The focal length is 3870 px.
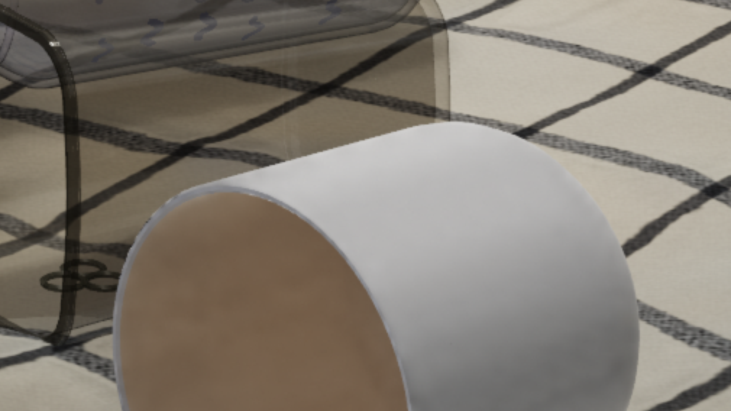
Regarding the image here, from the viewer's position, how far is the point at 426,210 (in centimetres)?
61.1

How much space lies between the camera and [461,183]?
2.035 feet

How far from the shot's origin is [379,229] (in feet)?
1.98

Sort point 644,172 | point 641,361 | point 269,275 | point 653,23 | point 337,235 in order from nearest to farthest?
point 337,235 < point 269,275 < point 641,361 < point 644,172 < point 653,23

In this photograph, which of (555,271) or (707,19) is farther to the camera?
(707,19)

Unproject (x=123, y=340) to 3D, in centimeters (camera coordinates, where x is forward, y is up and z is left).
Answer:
(63.8, -2.2, 4.0)

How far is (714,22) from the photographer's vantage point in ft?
3.02

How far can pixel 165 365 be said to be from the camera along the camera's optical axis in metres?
0.65

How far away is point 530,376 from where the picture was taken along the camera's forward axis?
61.2cm

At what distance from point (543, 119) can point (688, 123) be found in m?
0.03

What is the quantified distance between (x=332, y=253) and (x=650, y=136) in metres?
0.19

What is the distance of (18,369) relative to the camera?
2.312 ft

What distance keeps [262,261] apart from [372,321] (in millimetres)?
29

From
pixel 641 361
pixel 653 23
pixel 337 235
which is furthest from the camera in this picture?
pixel 653 23

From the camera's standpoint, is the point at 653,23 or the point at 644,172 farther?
the point at 653,23

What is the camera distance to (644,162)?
2.705 feet

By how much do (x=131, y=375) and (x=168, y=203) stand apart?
0.04 m

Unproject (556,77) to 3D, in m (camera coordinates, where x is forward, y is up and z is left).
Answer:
(0.885, 0.029, -0.044)

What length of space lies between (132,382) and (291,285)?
0.04m

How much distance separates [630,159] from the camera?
2.712 feet

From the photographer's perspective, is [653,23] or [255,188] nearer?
[255,188]

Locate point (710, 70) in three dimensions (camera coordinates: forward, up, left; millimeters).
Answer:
(889, 31, -79)

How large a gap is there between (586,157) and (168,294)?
0.20m
